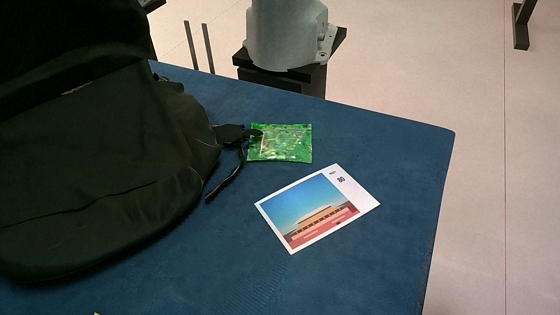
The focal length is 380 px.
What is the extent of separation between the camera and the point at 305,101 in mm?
662

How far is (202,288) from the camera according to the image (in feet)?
1.37

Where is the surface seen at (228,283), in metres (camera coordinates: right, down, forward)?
(-0.058, 0.142, 0.422)

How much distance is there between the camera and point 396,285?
41.3 cm

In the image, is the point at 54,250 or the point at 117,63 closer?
the point at 54,250

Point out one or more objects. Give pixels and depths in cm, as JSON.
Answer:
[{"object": "green packet", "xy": [297, 136], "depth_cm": 58.7}, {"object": "picture card", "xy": [293, 223], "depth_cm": 47.4}]

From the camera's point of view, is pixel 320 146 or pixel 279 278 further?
pixel 320 146

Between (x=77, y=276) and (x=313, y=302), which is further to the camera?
(x=77, y=276)

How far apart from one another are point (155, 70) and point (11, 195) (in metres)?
0.39

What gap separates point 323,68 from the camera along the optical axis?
80.1 centimetres

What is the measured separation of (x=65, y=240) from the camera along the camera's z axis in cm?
42.2

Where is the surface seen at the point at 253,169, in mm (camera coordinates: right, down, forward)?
(-38, 18, 547)

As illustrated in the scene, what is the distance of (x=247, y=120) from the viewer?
630 mm

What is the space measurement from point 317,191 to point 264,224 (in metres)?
0.09

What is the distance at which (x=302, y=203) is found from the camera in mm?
497

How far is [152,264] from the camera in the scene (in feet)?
1.45

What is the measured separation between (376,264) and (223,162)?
0.854 feet

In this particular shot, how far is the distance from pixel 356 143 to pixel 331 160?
0.179 feet
